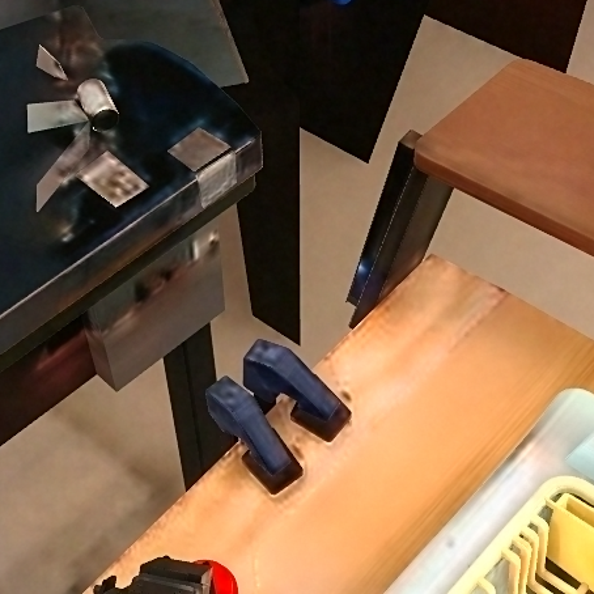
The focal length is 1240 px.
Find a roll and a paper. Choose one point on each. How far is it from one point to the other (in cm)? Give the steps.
Roll: at (96, 111), depth ≈ 106.7 cm
Paper: at (56, 115), depth ≈ 110.3 cm
Gap across the image ≈ 3.6 cm
Depth gap = 110.3 − 106.7 = 3.6 cm
Straight-line distance = √(gap across the image² + depth gap²) = √(3.6² + 3.6²) = 5.1 cm
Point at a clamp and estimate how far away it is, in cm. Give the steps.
Pixel: (283, 370)
Edge pixels: (247, 351), (333, 438)
Apparent size = √((333 − 247)² + (438 − 351)²) = 122 px
Real size ≈ 7.7 cm
Distance = focal length × real size / apparent size = 1240 × 7.7 / 122 = 78.3 cm
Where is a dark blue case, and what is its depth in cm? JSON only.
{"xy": [162, 144], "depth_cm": 106.6}
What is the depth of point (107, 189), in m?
1.038
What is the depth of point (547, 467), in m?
0.673
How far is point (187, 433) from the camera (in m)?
1.383
